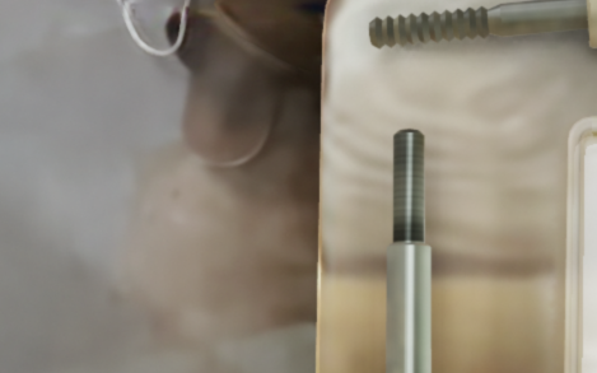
Question: Who is nearer to the camera, the silver rod at (x=414, y=307) or point (x=266, y=15)?
Answer: silver rod at (x=414, y=307)

Question: Answer this for the image: point (x=415, y=256) closer to the camera than point (x=259, y=42)? Return a boolean.
Answer: True

Question: From this vantage point, how far off is point (x=406, y=144)? Answer in cm.
Answer: 19.4

